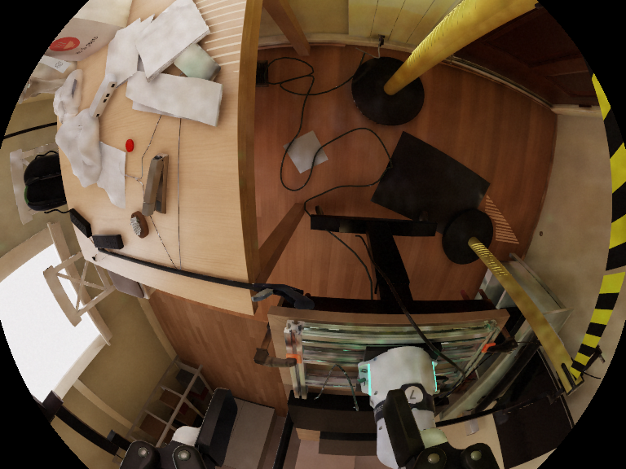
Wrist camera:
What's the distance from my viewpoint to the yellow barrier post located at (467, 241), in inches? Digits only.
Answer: 41
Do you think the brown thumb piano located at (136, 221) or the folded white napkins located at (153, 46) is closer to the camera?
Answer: folded white napkins
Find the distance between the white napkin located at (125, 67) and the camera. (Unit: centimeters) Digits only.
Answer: 28
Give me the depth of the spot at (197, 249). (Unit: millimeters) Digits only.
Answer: 465
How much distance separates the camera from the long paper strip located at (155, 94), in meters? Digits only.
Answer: 0.31
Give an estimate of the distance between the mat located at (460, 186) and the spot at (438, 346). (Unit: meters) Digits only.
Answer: 0.93
